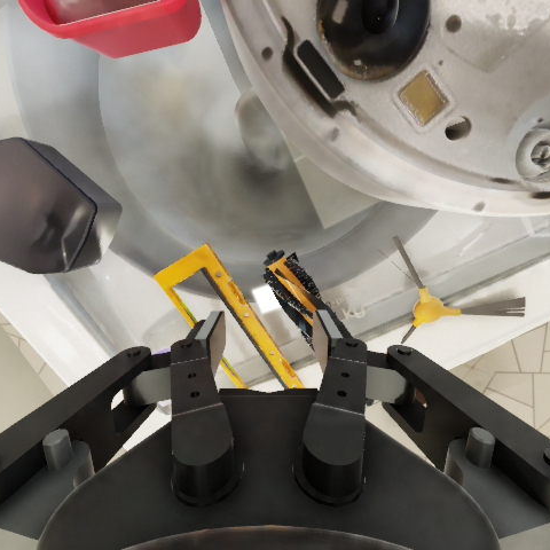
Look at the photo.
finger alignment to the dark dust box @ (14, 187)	Left by 19.0 centimetres / up by 8.1 centimetres
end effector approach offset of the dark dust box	7.1 centimetres
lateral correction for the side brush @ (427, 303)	Right
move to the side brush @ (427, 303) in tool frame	Right by 14.5 centimetres / down by 1.8 centimetres / forward by 9.5 centimetres
